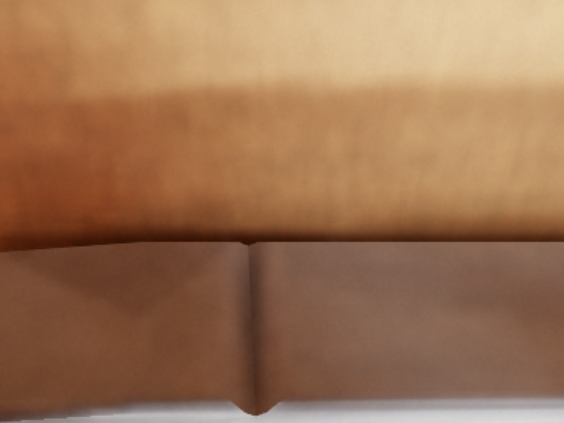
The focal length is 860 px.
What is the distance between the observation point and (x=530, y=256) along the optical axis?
0.066 metres

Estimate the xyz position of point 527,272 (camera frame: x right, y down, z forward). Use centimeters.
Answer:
(1.8, 0.5, 6.5)

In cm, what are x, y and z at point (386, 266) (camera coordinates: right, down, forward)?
(0.8, 0.4, 6.4)

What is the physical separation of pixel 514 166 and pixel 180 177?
27 millimetres

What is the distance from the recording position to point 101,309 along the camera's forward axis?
6.0 centimetres

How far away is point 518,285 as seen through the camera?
0.209 ft

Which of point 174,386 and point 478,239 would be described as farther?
point 478,239

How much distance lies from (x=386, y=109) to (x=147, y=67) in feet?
0.060

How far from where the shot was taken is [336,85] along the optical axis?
0.064 metres

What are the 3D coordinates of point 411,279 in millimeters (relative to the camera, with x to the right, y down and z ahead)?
(10, 5, 64)

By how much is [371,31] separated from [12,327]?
1.29 inches

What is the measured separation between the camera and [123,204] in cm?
7.0

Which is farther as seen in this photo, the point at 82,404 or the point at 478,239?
the point at 478,239

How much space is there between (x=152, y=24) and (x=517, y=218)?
0.035 metres

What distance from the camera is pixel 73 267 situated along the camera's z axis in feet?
0.207

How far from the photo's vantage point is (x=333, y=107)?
0.065 m

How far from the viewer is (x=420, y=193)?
7.1 cm

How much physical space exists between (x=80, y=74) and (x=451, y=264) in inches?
1.21

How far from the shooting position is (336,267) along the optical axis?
6.4cm
